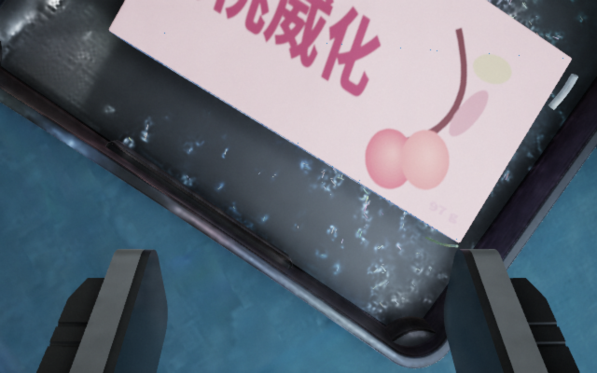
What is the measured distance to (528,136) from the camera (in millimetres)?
314

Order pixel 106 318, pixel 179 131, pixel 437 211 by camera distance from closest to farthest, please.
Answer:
1. pixel 106 318
2. pixel 437 211
3. pixel 179 131

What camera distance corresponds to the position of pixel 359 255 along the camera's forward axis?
31.3 centimetres

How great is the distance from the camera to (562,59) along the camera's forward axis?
0.27m

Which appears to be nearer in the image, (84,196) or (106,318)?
(106,318)

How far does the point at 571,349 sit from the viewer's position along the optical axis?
0.34 metres

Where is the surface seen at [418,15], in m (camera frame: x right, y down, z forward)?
(0.052, -0.074, 0.257)

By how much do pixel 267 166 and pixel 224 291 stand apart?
0.07m

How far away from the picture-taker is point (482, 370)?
98 millimetres

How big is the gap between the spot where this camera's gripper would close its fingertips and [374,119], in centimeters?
15.6

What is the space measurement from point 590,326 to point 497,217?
3.50 inches

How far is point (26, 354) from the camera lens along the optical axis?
309 millimetres

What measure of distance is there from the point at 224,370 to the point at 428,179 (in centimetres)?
15.2

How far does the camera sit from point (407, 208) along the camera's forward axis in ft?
0.87

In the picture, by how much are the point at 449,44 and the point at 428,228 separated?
101 millimetres

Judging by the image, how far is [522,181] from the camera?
1.035 ft

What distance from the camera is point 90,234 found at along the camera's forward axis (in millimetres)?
306

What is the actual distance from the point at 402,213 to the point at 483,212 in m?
0.04

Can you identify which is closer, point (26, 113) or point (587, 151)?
point (26, 113)

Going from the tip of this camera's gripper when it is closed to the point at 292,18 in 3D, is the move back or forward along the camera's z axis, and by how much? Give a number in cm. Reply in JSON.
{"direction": "forward", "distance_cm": 13.7}

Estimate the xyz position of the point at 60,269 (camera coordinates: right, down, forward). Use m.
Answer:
(-0.123, 0.043, 0.306)

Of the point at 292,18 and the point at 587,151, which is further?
the point at 587,151

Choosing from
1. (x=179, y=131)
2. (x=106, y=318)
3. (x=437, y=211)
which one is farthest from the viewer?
(x=179, y=131)

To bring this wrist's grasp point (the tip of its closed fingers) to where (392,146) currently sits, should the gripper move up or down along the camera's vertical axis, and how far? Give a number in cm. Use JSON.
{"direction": "up", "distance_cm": 3.8}

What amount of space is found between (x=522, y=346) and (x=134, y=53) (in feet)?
0.81

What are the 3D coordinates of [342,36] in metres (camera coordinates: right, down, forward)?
(0.019, -0.065, 0.255)

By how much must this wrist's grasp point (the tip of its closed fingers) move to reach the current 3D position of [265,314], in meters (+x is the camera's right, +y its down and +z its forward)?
(-0.019, 0.049, 0.203)
